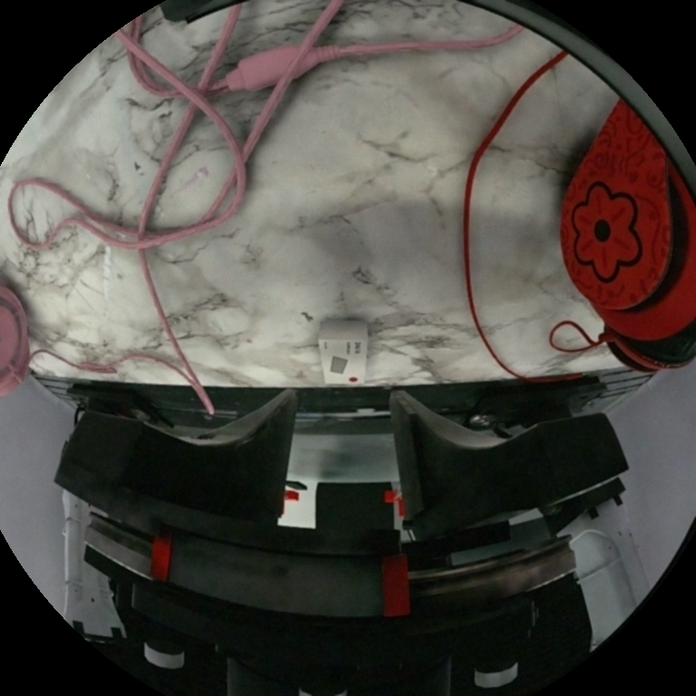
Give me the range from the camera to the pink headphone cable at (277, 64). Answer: 5.4 centimeters
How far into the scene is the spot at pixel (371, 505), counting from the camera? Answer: 136.7 centimeters
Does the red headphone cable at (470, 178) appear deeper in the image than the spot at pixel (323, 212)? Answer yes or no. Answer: No
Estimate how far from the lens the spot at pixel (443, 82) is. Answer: 6.3 centimeters
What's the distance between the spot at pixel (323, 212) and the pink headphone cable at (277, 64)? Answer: 7.1 centimeters
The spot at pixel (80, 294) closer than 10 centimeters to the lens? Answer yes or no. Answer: No
